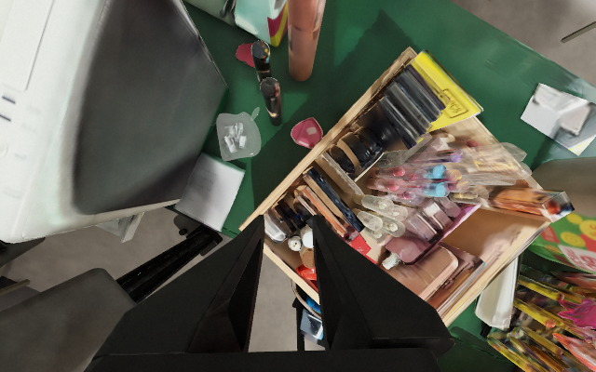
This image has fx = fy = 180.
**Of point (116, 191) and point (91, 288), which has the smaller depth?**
Point (116, 191) is the nearer one.

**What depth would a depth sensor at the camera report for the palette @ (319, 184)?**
I'd say 19.4 cm.

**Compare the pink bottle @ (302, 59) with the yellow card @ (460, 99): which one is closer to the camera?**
It looks like the yellow card is nearer.

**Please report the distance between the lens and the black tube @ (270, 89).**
Its depth is about 18.6 cm.

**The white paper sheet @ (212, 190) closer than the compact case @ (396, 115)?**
no

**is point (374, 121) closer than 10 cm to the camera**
no

